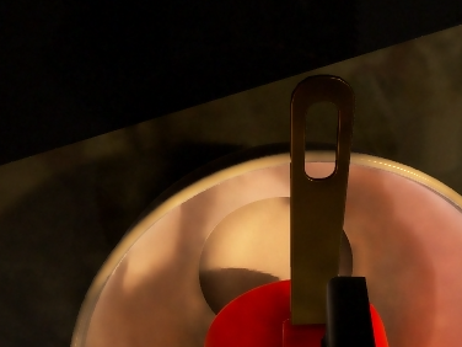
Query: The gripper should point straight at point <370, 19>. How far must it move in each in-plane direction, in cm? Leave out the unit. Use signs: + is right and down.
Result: [-1, -4]
